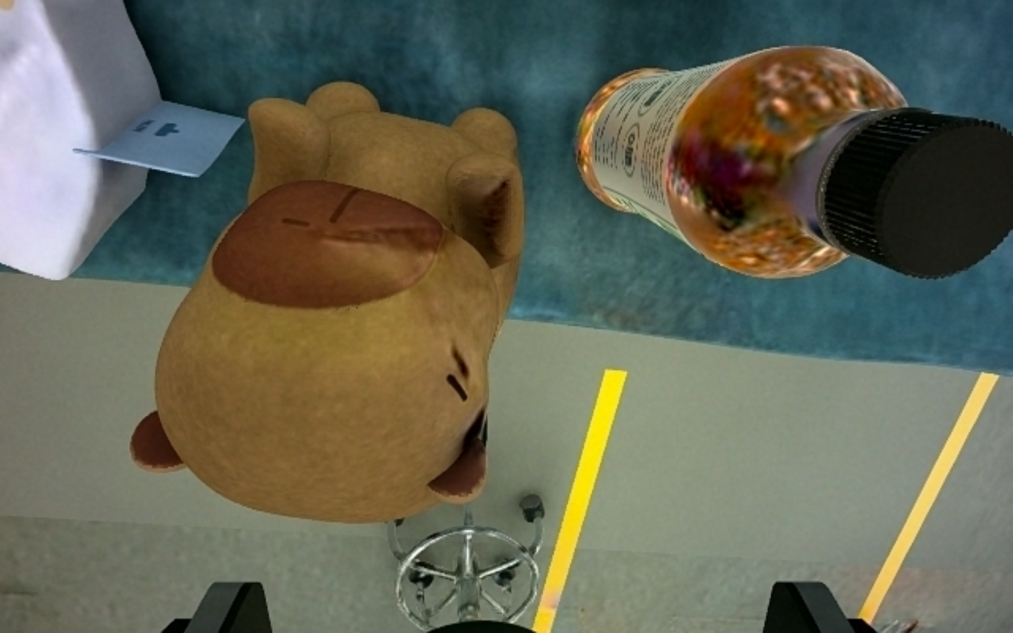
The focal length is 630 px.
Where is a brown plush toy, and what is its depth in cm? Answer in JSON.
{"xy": [349, 314], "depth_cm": 15.3}
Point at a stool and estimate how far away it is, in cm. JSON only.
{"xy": [534, 510], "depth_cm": 126.0}
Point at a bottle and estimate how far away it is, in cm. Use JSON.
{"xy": [728, 166], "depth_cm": 15.6}
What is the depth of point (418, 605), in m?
1.234
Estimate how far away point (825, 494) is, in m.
1.379
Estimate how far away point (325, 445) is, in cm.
15.4
